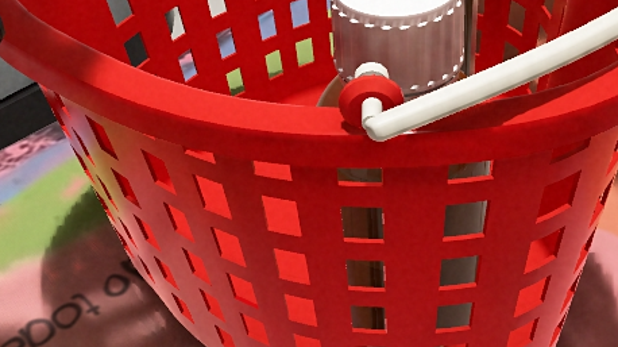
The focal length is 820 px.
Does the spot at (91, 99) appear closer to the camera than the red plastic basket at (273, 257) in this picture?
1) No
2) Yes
2
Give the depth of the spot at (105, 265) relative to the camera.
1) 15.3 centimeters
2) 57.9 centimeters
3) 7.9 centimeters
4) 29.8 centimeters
4
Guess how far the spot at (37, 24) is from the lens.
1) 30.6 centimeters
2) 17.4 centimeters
2
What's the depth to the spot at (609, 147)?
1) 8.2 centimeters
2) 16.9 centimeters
2
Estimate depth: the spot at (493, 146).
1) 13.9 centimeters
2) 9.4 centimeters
1
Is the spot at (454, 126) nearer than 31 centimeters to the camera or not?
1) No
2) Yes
2
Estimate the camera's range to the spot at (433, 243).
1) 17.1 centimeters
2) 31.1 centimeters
1
